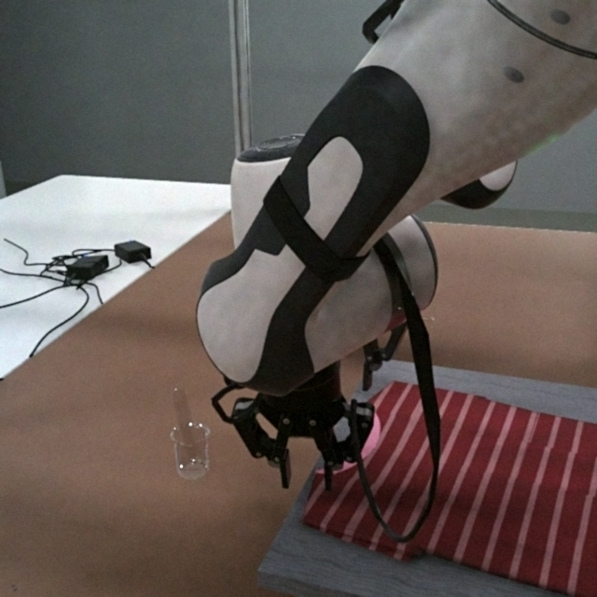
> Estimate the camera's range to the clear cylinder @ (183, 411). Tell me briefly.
875 millimeters, roughly.
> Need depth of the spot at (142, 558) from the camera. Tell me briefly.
That's 815 millimeters.
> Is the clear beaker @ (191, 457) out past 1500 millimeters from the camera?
no
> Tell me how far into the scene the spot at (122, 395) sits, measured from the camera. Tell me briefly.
1144 millimeters, roughly.
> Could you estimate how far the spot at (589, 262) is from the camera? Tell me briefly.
1660 millimeters or so.
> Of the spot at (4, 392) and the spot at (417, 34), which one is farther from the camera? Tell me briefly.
That would be the spot at (4, 392).
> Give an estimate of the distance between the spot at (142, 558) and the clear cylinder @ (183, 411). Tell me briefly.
168 millimeters
